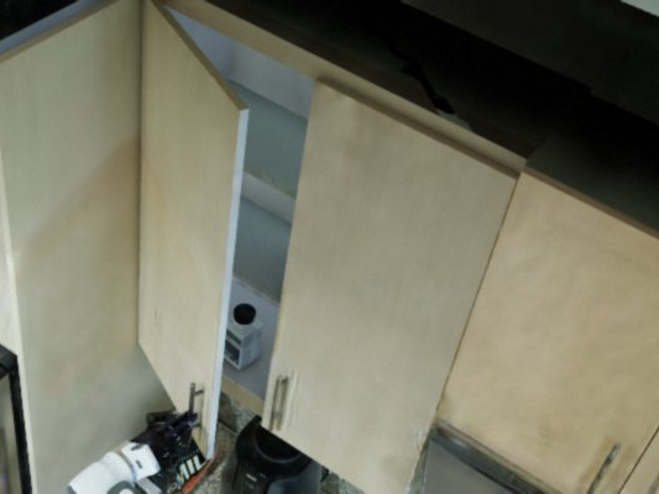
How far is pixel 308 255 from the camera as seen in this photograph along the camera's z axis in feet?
6.785

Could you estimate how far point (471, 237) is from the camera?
1.798 metres

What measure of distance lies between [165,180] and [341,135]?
47.3cm

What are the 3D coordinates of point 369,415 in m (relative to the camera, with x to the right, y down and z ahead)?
(0.088, 0.374, 2.248)

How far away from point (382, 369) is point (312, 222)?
14.27 inches

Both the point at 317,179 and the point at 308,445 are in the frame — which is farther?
the point at 308,445

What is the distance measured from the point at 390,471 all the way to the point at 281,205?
689 mm

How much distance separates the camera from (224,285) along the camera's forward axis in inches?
79.02

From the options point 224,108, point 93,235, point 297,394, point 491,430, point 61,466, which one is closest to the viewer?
point 224,108

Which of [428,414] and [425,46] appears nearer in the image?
[425,46]

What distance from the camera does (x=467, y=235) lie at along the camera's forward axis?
1.799 meters

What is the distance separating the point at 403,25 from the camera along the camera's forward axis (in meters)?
1.915

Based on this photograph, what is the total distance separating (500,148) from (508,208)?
0.341 ft

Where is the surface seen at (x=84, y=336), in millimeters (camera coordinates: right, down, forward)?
(-582, 213, 2398)

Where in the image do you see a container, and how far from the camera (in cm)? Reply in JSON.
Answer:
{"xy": [250, 329], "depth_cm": 247.8}

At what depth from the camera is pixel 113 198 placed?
220.9cm

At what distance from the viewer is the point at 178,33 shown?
184.9cm

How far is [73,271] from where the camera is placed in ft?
7.265

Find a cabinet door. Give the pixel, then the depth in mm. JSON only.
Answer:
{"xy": [187, 124], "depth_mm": 1929}
